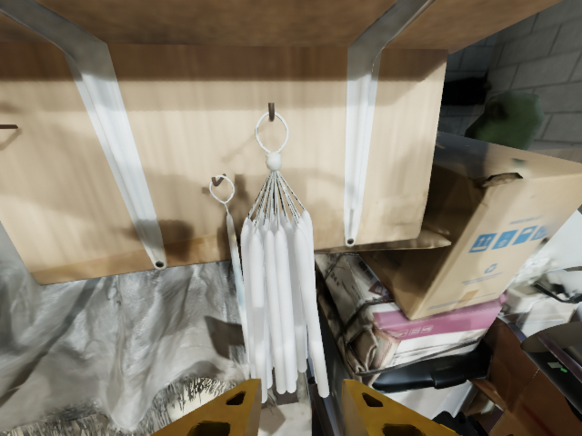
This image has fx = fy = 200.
Q1. camera to the single candle at (235, 258) distance pls
Tell me briefly.
A1. It's 202 mm away.

Q2. Report the point-to-point distance between the pink box at (395, 339) and the point at (183, 193). Tell me briefly.
A2. My estimate is 552 mm.

Q3. How far into the scene is the pink box at (395, 339), counting from the camera? Tell me briefly.
A3. 482 mm.

Q4. Can you estimate how far the point at (388, 101) is from the single candle at (235, 258)? Tell me briefly.
A4. About 206 mm apart.

Q5. Which one is closer to the lens, the point at (271, 114) or the point at (183, 193), in this image? Tell me briefly.
A5. It's the point at (271, 114).

Q6. Which is the more faraway one, the point at (344, 209) or the point at (231, 89)? Tell me briefly.
A6. The point at (344, 209), it's more distant.

Q7. Which is the far one, the point at (268, 68) or the point at (393, 129)? Tell me briefly.
A7. The farther one is the point at (393, 129).

Q8. What distance is the point at (388, 101) from the camera at? Tell me briefly.
A8. The point at (388, 101) sits about 183 mm away.

